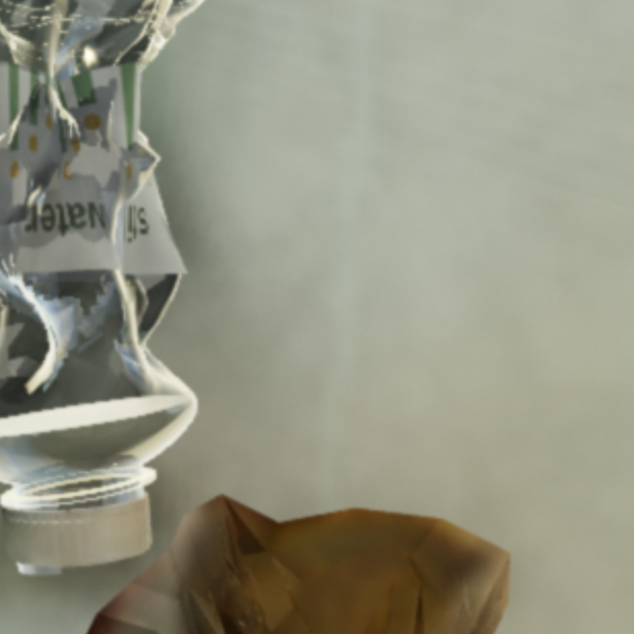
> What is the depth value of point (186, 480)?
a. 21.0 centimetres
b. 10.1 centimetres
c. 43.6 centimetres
a
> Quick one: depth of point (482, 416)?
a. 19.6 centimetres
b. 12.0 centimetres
a
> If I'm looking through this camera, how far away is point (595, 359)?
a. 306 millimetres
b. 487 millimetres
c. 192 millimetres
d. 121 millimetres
c
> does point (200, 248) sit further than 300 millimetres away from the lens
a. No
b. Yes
a
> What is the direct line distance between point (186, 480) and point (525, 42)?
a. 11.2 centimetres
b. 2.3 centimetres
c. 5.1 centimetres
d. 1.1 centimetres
a
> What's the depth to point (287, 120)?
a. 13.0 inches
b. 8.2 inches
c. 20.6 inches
b
